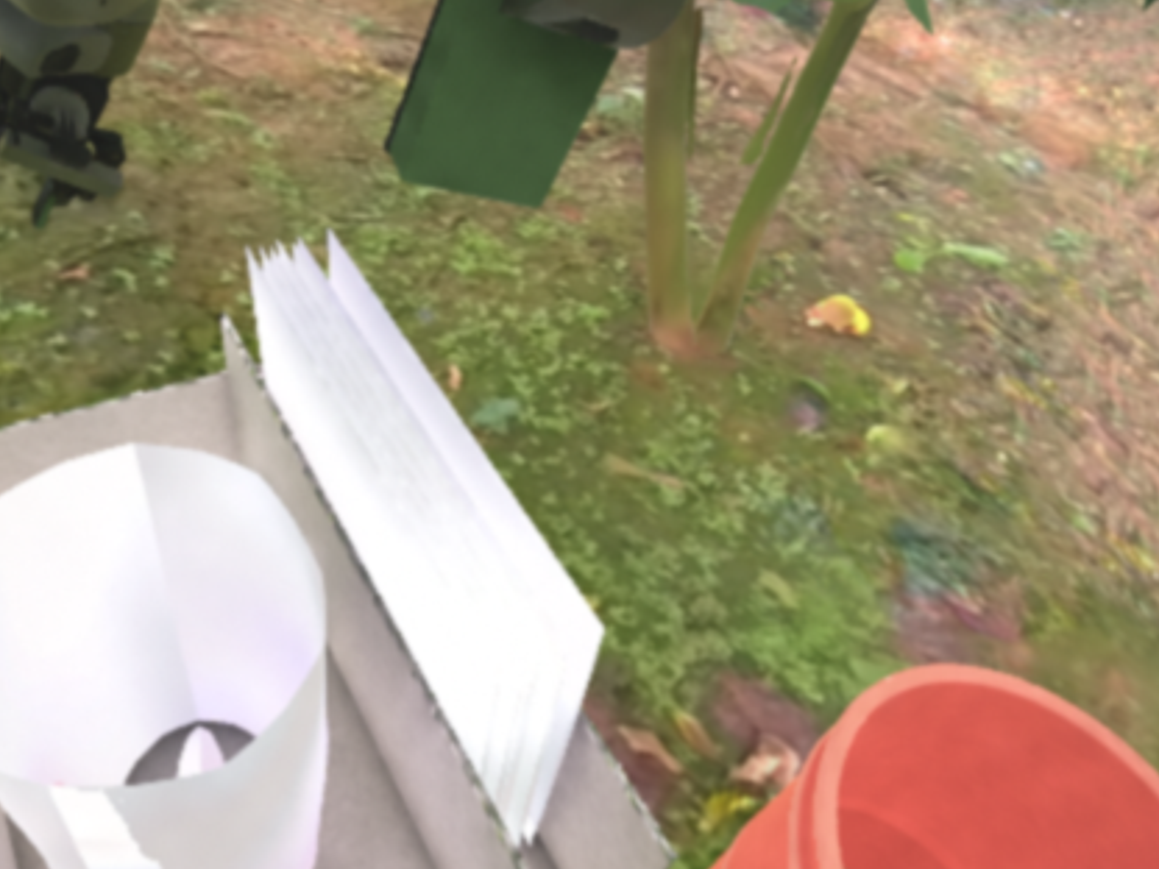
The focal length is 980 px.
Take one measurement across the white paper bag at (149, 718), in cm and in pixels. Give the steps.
True span ≈ 8.9 cm
Opposite edges: (11, 815), (325, 598)
Apparent span = √((325 - 11)² + (815 - 598)²) = 382 px
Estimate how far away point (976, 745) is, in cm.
65.8
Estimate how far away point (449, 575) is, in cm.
25.6
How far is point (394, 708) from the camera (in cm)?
33.0
